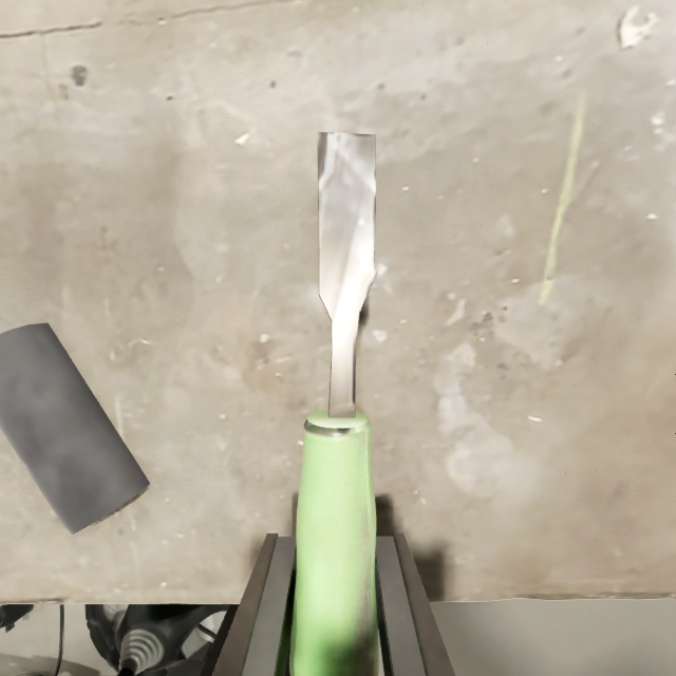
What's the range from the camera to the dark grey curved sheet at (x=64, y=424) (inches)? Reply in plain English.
I'd say 5.7 in.

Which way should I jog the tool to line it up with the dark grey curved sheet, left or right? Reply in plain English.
That's left.

